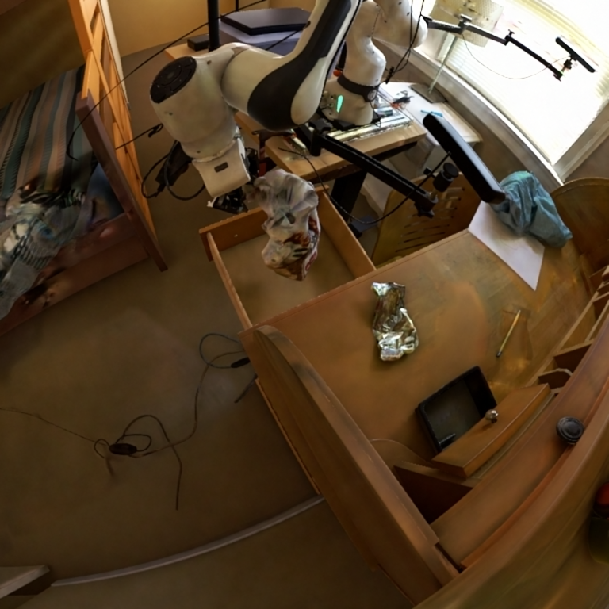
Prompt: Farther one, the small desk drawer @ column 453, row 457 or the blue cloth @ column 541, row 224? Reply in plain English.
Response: My answer is the blue cloth.

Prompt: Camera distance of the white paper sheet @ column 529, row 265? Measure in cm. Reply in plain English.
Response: Estimated at 74.6 centimeters.

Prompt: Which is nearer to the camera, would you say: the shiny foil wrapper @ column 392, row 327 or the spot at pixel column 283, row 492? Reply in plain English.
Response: The shiny foil wrapper @ column 392, row 327 is closer to the camera.

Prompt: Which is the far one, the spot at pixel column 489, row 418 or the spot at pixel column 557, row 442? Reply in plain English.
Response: The spot at pixel column 489, row 418 sits farther back.

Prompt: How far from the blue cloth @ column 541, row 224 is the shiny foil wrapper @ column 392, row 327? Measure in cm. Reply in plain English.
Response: It comes to 64.5 centimeters.

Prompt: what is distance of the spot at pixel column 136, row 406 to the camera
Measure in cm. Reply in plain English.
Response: Approximately 117.2 centimeters.

